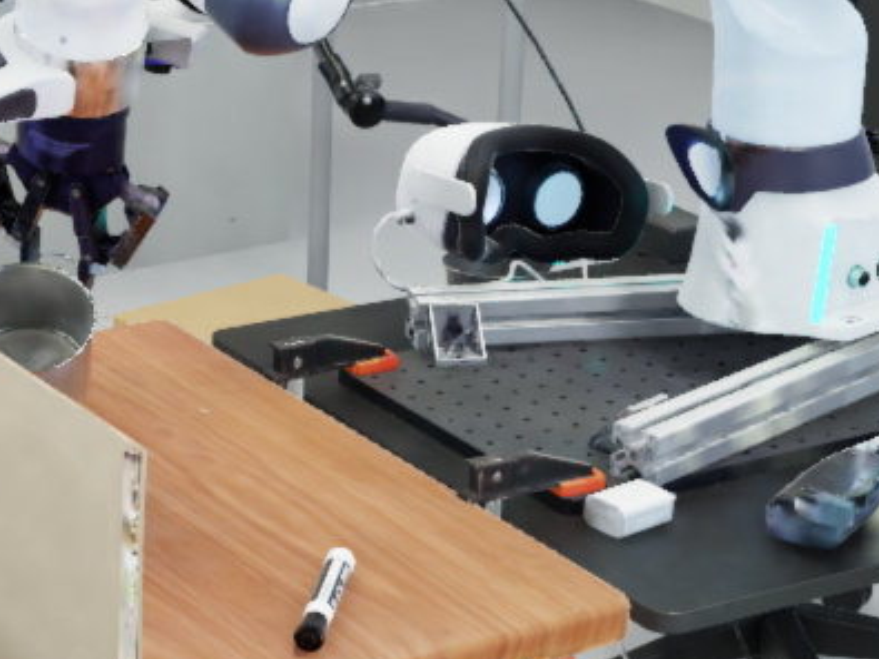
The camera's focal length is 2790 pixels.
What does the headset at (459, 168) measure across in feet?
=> About 0.4 feet.
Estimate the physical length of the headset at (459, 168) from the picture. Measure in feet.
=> About 0.7 feet.
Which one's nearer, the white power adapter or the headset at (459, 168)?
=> The white power adapter.
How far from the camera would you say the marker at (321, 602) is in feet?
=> About 5.6 feet.
